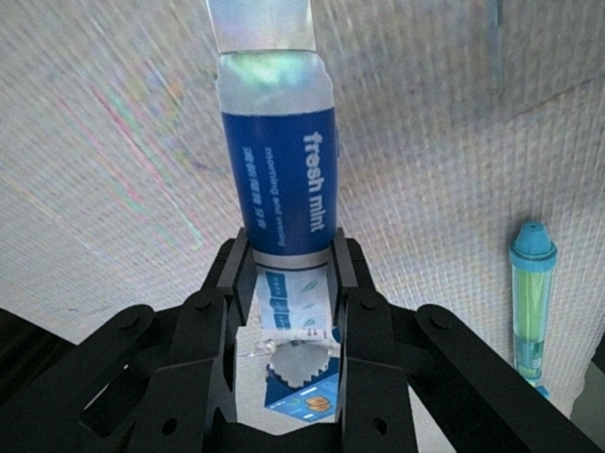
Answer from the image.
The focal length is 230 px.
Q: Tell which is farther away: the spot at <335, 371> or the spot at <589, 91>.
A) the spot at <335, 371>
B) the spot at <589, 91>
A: A
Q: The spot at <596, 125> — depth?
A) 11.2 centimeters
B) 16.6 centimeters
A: B
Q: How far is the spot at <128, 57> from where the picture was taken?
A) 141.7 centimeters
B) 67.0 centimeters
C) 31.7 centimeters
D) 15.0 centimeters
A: D
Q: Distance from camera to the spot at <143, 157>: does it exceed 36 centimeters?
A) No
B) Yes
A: A
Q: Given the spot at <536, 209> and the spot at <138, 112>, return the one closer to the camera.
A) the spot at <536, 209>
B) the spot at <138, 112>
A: B
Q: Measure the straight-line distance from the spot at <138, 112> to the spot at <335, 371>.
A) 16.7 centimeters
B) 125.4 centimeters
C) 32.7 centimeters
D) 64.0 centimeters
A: C
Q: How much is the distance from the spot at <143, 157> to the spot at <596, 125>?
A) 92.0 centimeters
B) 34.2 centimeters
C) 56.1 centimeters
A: B
